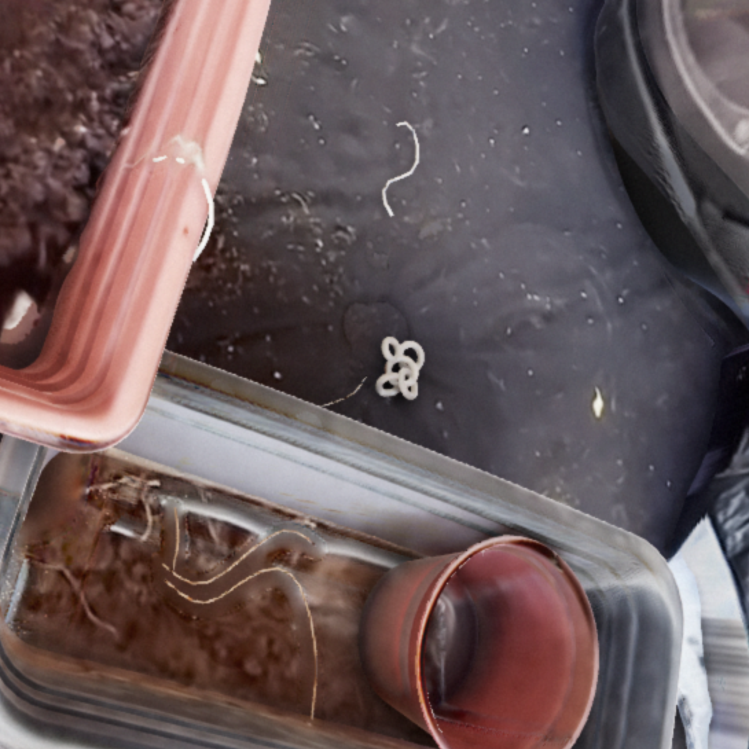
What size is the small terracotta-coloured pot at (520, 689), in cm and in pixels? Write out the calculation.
Real size ≈ 10.1 cm
Edge pixels: (419, 725), (566, 563)
Apparent size = √((566 − 419)² + (725 − 563)²) = 219 px
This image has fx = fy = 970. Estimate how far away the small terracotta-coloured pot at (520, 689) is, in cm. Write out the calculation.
Distance = focal length × real size ÷ apparent size = 970 × 10.1 ÷ 219 = 44.7 cm
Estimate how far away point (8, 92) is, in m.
0.357
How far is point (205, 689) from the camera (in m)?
0.432
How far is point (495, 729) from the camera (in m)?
0.455
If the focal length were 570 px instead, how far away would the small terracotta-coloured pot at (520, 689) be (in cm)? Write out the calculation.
Distance = focal length × real size ÷ apparent size = 570 × 10.1 ÷ 219 = 26.3 cm
